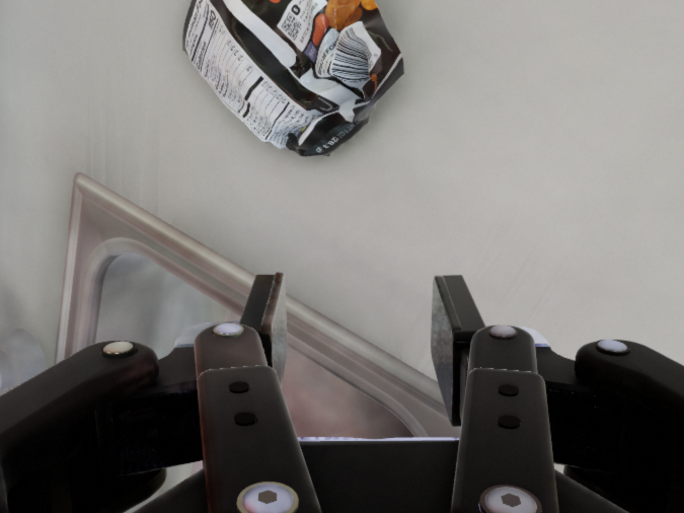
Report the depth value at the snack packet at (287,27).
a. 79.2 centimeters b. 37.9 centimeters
b. 37.9 centimeters
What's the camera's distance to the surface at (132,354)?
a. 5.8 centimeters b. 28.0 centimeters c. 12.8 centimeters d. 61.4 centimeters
c. 12.8 centimeters
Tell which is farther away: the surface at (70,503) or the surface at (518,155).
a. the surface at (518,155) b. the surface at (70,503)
a. the surface at (518,155)
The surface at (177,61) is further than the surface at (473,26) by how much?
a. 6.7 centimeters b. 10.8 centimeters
b. 10.8 centimeters
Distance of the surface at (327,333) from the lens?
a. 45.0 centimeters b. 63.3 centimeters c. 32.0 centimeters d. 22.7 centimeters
a. 45.0 centimeters
